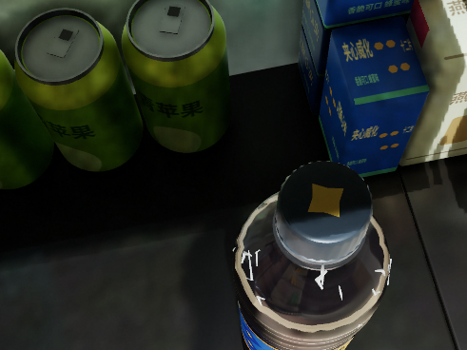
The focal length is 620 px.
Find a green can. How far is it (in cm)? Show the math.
Pixel: (188, 28)
Endpoints: (129, 73), (228, 65)
Size in pixels = sqrt((228 - 129)**2 + (73 - 65)**2) = 99 px
Physical size ~ 6.3 cm
Depth = focal length * physical size / size in pixels = 620 * 6.3 / 99 = 39.5 cm
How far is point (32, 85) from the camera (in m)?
0.375
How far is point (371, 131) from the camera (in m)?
0.392
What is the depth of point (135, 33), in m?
0.378
